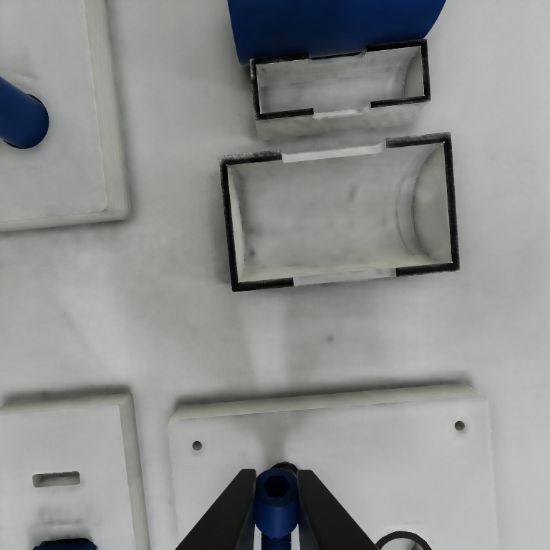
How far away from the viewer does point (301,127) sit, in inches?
3.4in
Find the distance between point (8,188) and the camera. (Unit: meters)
0.082m
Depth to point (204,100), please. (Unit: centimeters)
9.3cm
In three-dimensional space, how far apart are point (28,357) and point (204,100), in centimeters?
11.8cm
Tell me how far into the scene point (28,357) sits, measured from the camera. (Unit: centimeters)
9.8cm
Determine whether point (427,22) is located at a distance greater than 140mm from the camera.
no
